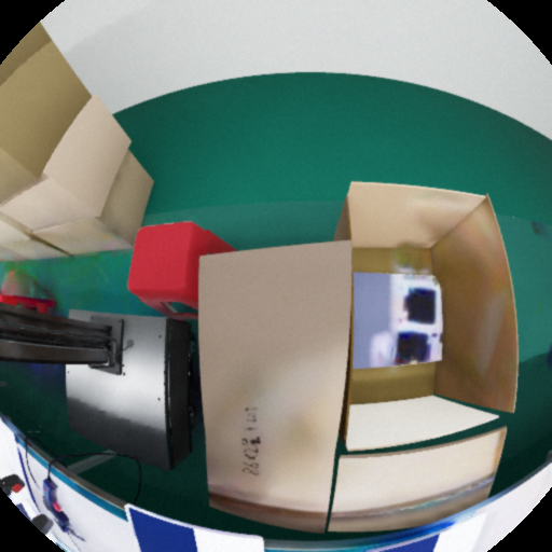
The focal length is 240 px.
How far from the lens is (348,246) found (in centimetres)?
41.2

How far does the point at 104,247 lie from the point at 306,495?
1533 mm

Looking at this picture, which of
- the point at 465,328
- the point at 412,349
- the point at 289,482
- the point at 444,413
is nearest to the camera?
the point at 289,482

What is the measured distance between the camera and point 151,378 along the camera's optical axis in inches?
24.33

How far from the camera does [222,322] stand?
0.411 metres

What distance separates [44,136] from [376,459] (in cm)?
130.8

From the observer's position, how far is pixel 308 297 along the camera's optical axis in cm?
39.8

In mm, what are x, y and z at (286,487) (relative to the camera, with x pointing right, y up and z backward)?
(18, -375, -307)

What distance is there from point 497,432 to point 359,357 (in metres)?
0.445

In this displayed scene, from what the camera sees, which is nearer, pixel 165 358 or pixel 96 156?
pixel 165 358

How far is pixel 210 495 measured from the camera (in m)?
0.322

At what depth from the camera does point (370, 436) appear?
14.72 inches

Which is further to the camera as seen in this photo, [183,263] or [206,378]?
[183,263]

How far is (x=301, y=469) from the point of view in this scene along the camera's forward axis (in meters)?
0.314

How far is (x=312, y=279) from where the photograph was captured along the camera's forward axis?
1.328 feet

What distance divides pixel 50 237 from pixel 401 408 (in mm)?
1921

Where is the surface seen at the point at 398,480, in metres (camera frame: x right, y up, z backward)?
(0.216, -0.361, -0.273)
